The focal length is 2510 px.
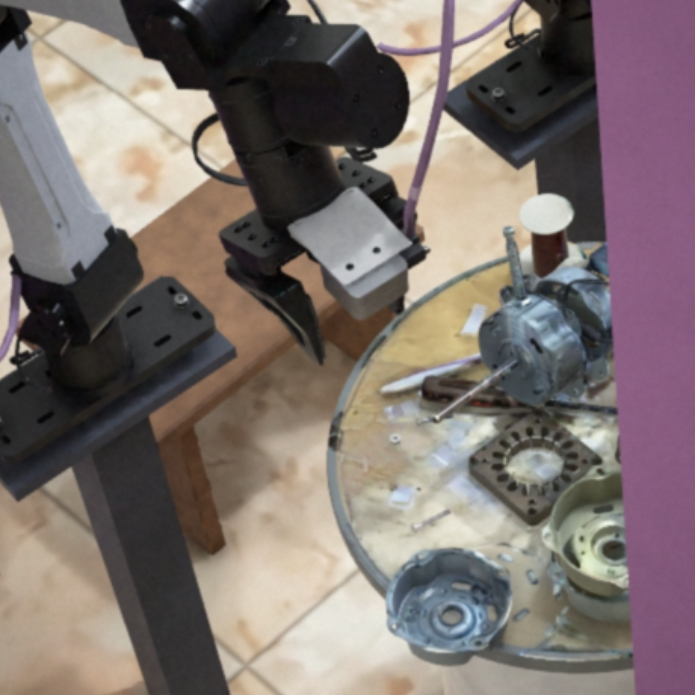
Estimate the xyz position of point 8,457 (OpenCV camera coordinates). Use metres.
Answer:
(-0.256, 0.083, 1.892)

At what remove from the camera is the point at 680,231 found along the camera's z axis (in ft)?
2.40

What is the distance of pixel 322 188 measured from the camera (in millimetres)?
1548

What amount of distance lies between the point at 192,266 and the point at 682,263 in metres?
1.65

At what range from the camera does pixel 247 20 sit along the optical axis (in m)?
1.50

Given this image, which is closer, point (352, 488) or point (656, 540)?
point (656, 540)

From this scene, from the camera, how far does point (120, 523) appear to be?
205.5 centimetres

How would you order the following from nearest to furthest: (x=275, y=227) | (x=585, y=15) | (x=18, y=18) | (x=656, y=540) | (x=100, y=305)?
1. (x=656, y=540)
2. (x=275, y=227)
3. (x=18, y=18)
4. (x=100, y=305)
5. (x=585, y=15)

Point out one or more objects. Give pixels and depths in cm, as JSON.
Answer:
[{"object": "brown square stator plate", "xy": [514, 494], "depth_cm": 183.3}, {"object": "grey metal housing", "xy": [429, 633], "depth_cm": 177.8}, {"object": "olive metal housing", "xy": [580, 522], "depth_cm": 178.6}, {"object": "grey motor", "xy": [552, 311], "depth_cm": 183.9}]

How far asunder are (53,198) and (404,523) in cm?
35.0

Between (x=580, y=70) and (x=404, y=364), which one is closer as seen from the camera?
(x=404, y=364)

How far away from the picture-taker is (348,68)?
4.765ft

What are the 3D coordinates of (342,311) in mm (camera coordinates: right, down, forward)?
(-5, -35, 2505)

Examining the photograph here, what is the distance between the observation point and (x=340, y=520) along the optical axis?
6.075 feet

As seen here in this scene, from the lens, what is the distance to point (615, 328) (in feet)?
2.62

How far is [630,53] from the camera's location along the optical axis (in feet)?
2.27

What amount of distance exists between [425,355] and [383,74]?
0.50m

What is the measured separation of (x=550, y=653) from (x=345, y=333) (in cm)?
82.2
